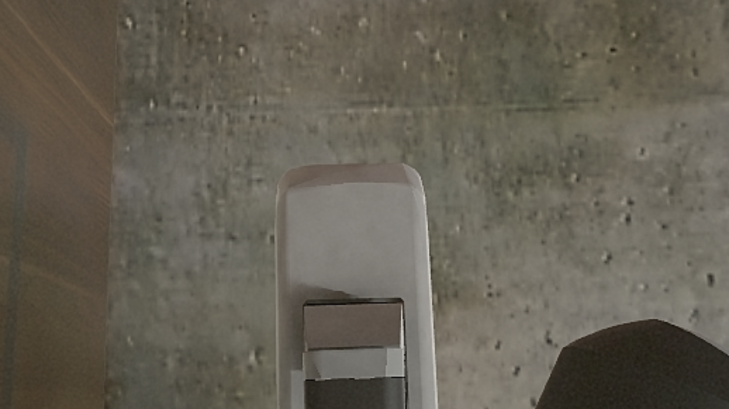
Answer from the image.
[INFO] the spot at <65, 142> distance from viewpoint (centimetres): 72.9
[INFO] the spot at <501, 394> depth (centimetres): 83.1
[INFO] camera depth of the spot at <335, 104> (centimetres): 89.1
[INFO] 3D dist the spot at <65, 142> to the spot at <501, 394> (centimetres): 44.3
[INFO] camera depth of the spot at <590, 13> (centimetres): 91.5
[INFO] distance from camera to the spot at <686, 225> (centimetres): 86.7
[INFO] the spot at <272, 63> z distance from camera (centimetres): 90.0
